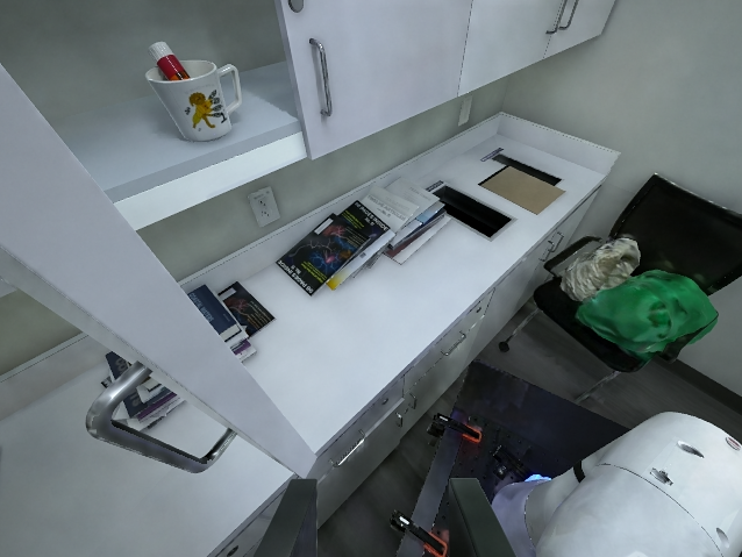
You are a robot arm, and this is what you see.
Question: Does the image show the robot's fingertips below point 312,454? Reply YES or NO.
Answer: YES

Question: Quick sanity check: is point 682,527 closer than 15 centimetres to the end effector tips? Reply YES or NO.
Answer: NO

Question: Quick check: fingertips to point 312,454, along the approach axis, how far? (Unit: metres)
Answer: 0.173 metres

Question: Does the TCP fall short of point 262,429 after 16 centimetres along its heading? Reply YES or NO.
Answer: NO

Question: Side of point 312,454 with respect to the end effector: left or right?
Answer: left

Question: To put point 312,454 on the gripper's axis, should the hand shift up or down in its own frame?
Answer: down

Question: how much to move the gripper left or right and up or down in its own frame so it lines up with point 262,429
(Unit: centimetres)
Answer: left by 6.4 centimetres / down by 1.3 centimetres

